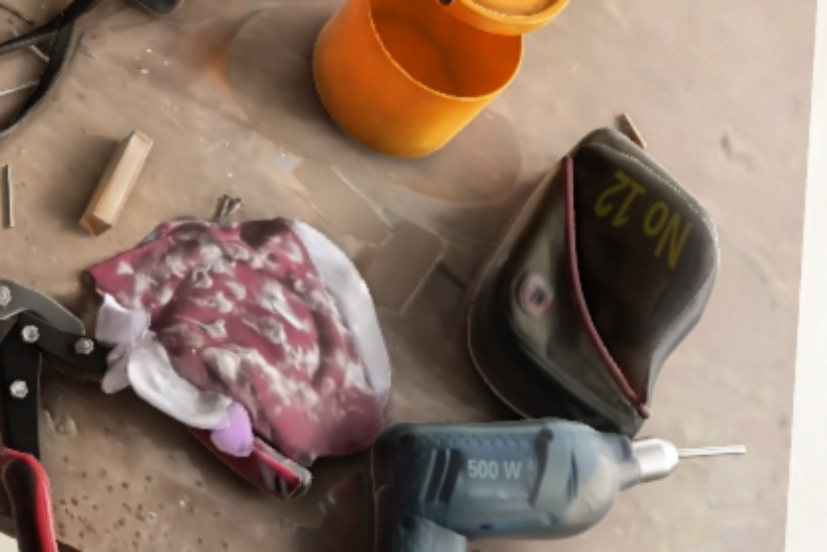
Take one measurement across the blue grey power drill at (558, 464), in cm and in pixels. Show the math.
Real size: about 7.0 cm
Opposite edges: (557, 419), (560, 539)
Size in the image = sqrt((560 - 557)^2 + (539 - 419)^2) = 120 px
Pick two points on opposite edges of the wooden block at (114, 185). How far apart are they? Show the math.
Real size: about 6.9 cm
Opposite edges: (91, 233), (141, 133)
Size in the image = sqrt((141 - 91)^2 + (233 - 133)^2) = 112 px
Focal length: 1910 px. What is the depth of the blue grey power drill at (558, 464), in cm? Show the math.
Depth = focal length * real size / size in the image = 1910 * 7.0 / 120 = 111.4 cm
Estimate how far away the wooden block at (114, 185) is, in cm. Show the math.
Depth = focal length * real size / size in the image = 1910 * 6.9 / 112 = 117.7 cm
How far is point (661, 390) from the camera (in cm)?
125.8
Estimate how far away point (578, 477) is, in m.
1.118
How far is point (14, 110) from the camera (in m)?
1.143
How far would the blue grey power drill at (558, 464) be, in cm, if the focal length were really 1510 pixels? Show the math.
Depth = focal length * real size / size in the image = 1510 * 7.0 / 120 = 88.1 cm
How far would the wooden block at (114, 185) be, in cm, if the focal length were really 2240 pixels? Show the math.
Depth = focal length * real size / size in the image = 2240 * 6.9 / 112 = 138.0 cm
